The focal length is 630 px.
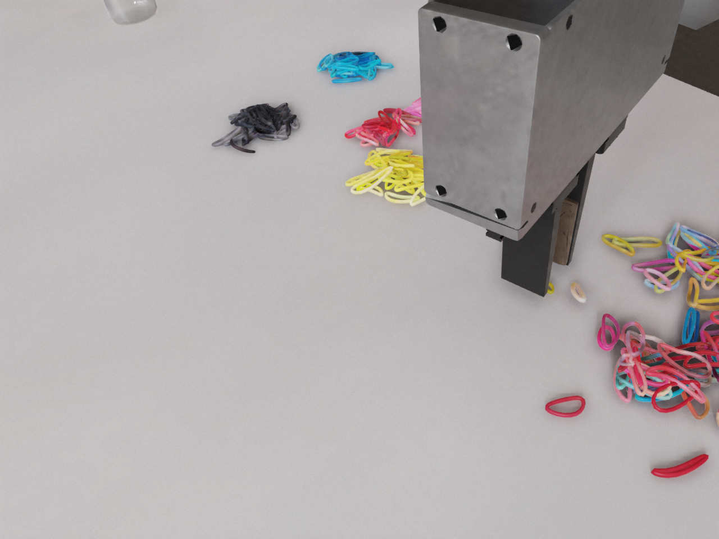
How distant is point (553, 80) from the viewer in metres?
0.203

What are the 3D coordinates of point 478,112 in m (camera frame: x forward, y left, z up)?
(0.214, -0.040, 0.053)

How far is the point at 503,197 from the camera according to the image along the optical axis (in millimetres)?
231

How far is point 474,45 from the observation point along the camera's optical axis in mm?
199

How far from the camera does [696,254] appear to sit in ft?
1.177

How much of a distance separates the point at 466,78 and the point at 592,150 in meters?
0.090

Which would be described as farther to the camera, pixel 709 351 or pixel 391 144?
pixel 391 144

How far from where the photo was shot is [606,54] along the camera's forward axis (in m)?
0.234

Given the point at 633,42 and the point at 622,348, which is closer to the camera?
the point at 633,42

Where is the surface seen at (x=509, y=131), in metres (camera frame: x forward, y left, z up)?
(0.211, -0.050, 0.046)

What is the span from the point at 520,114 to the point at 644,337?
17.1cm

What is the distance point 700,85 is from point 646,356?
0.554 metres

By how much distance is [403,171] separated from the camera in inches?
16.96

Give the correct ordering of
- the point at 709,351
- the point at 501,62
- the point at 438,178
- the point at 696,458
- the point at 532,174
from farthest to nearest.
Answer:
1. the point at 709,351
2. the point at 696,458
3. the point at 438,178
4. the point at 532,174
5. the point at 501,62

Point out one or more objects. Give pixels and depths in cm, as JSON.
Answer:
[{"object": "red rubber band", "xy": [680, 467], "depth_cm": 27.5}]

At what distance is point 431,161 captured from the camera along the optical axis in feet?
0.801

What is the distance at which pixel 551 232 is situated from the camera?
0.993 ft
